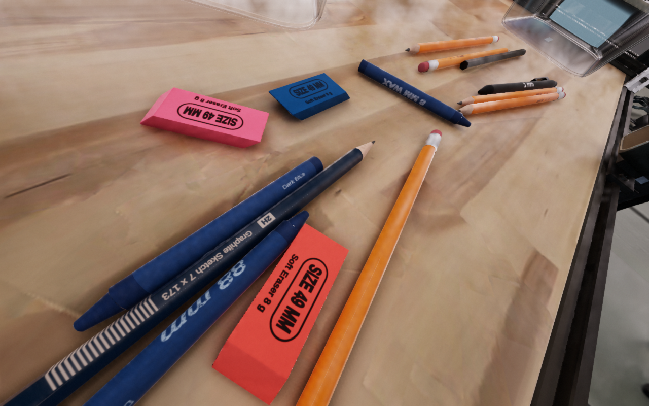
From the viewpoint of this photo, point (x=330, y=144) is 0.113 meters away.
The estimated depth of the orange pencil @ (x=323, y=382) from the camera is 0.058 meters.
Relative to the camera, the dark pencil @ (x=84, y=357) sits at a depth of 0.049 meters.
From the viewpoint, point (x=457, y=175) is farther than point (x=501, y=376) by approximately 0.049 meters.
